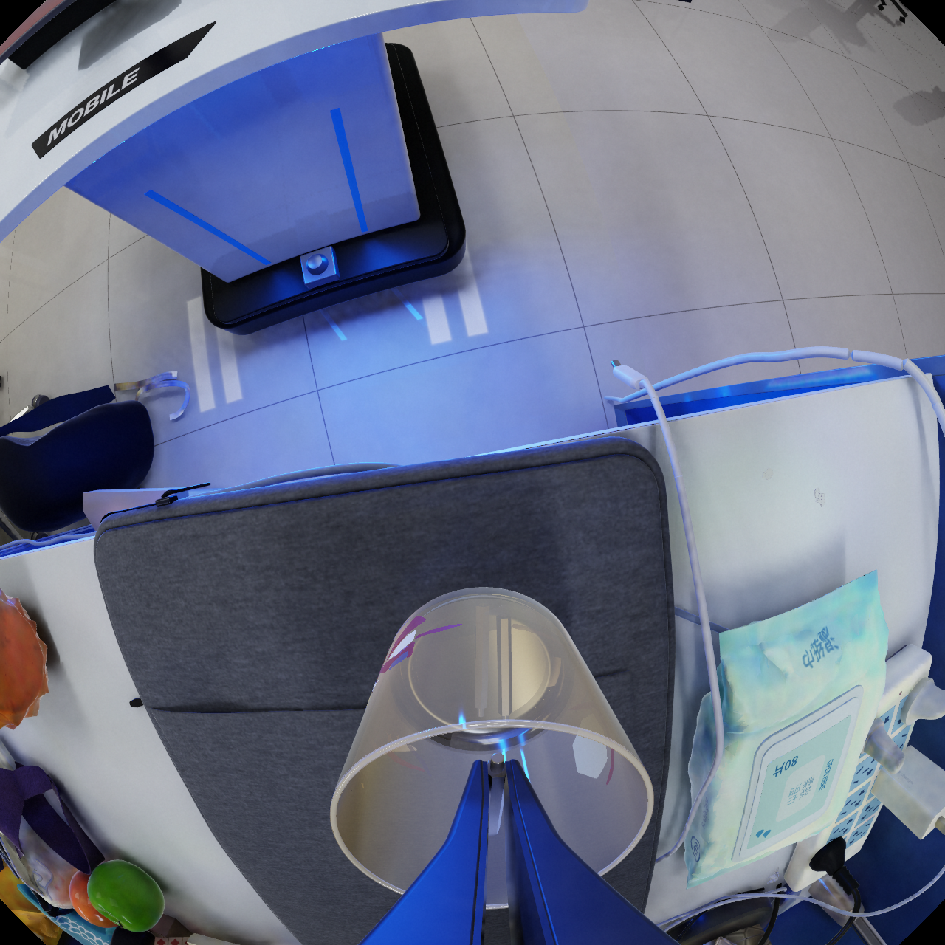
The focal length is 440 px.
Find the offset of the plug seen at column 906, row 712 from the fingertip point, expressed in the gripper frame. In centimetres, please. Use signs: + is right and up and forward.
=> +29.7, -9.2, +8.6
